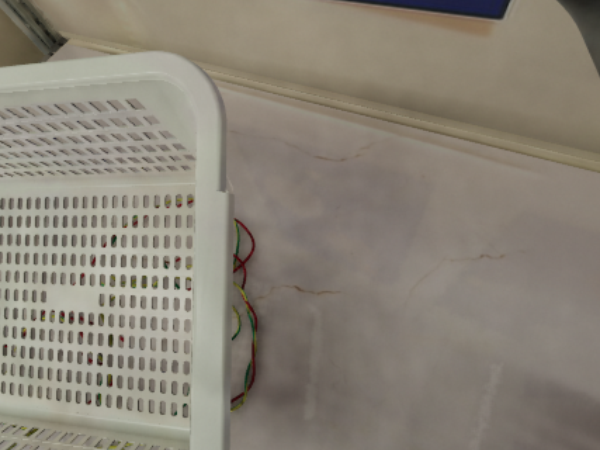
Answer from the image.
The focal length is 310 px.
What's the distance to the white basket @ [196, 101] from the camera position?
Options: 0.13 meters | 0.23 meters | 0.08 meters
0.13 meters
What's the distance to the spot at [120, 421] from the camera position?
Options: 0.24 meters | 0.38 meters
0.24 meters
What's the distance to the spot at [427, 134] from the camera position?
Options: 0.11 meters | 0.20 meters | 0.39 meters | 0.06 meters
0.39 meters
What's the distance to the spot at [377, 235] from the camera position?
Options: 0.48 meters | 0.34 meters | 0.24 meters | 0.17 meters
0.34 meters
